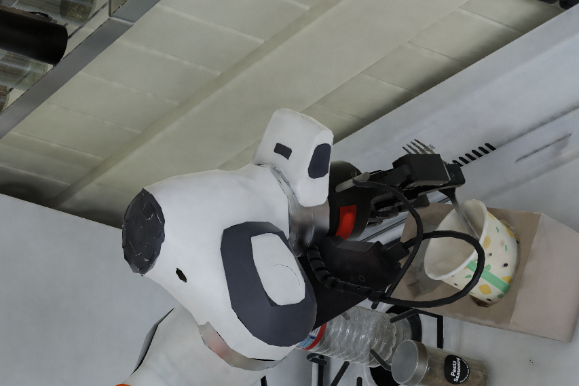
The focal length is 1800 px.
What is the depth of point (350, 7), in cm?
176.5
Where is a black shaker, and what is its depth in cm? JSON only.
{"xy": [24, 41], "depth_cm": 174.0}
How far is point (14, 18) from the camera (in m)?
1.737
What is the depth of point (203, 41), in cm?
186.1
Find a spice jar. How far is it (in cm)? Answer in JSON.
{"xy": [439, 379], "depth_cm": 176.1}
